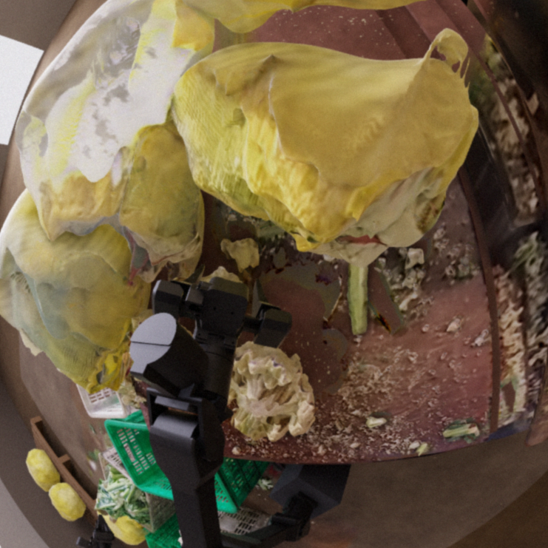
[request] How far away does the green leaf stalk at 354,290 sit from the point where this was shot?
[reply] 48.4 cm
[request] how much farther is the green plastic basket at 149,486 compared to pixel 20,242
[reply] 51.3 cm
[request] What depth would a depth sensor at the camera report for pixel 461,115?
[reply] 21.2 cm
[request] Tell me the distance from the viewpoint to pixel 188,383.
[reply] 25.2 cm
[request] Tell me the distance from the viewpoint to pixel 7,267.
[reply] 38.1 cm
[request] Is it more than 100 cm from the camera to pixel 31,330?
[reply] no
